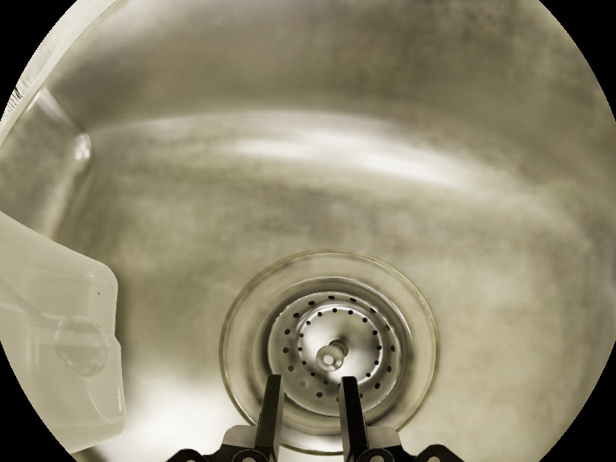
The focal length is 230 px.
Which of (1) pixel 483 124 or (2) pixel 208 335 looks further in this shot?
(2) pixel 208 335

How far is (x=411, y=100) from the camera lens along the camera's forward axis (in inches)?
3.54

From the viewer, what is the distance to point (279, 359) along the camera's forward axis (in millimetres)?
133

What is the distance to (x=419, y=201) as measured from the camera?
0.388ft

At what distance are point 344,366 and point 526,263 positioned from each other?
141 millimetres

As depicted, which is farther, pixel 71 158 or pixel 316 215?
pixel 71 158

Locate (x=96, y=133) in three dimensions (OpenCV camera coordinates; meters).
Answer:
(-0.245, -0.113, 0.160)

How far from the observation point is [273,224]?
127 mm

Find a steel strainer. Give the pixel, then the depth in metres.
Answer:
(332, 334), 0.135 metres

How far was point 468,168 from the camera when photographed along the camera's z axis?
4.18 inches

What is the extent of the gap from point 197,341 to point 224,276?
0.142 feet

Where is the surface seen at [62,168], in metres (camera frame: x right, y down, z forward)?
(-0.318, -0.081, 0.158)

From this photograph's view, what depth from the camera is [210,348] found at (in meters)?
0.11

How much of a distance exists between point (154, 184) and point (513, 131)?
24.7cm

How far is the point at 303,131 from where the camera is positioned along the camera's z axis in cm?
12.3

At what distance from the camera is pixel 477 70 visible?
0.197 feet

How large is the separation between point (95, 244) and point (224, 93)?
177mm

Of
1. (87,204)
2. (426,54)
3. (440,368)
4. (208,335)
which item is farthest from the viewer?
(87,204)
